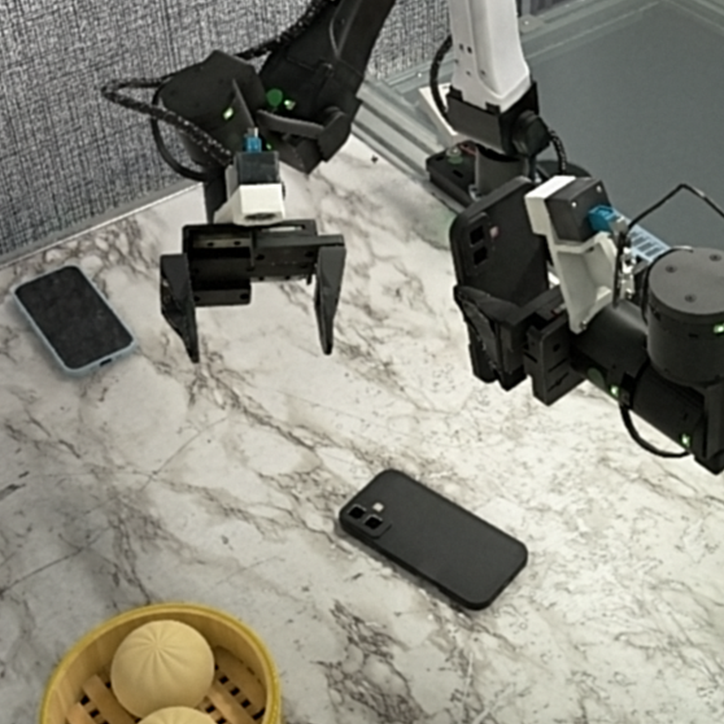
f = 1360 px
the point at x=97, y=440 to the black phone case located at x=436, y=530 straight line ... 12.6 in
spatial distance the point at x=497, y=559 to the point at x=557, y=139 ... 22.2 in
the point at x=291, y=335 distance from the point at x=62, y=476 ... 10.1 in
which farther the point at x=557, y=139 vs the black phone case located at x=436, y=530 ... The point at x=557, y=139
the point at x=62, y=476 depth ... 46.6 in
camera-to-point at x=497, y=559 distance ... 42.6 in
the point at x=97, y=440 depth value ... 47.7 in
